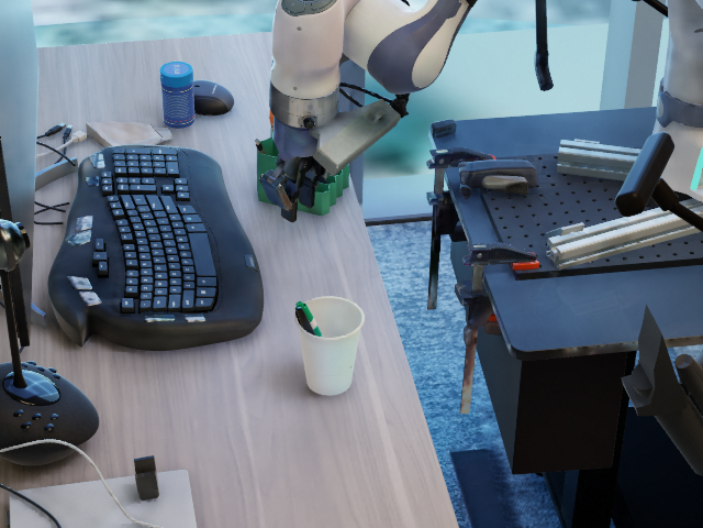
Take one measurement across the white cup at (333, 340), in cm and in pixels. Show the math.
True size ≈ 12.8 cm
Edge pixels: (325, 295), (343, 391)
Size in the image = √((343 − 325)² + (391 − 295)²) = 98 px
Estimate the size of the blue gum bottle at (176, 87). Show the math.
True size ≈ 10.8 cm
Edge pixels: (175, 61), (178, 128)
Size in the image = √((178 − 175)² + (128 − 61)²) = 67 px
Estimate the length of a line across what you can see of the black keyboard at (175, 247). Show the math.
True size ≈ 27.4 cm
Edge pixels: (60, 247), (252, 247)
Size in the image = 252 − 60 = 192 px
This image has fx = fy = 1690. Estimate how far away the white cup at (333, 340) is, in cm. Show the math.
Depth = focal length × true size / size in the image = 1690 × 12.8 / 98 = 220.7 cm
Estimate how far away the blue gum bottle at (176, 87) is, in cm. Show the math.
Depth = focal length × true size / size in the image = 1690 × 10.8 / 67 = 272.4 cm
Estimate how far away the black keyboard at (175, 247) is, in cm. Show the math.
Depth = focal length × true size / size in the image = 1690 × 27.4 / 192 = 241.2 cm
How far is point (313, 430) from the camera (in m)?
2.16
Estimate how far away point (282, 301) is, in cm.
237.7
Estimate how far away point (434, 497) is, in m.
2.06
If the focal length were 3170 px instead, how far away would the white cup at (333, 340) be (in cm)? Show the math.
Depth = focal length × true size / size in the image = 3170 × 12.8 / 98 = 414.0 cm
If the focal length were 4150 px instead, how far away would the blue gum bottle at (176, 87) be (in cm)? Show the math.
Depth = focal length × true size / size in the image = 4150 × 10.8 / 67 = 669.0 cm
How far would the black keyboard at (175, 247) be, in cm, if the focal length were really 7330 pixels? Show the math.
Depth = focal length × true size / size in the image = 7330 × 27.4 / 192 = 1046.1 cm
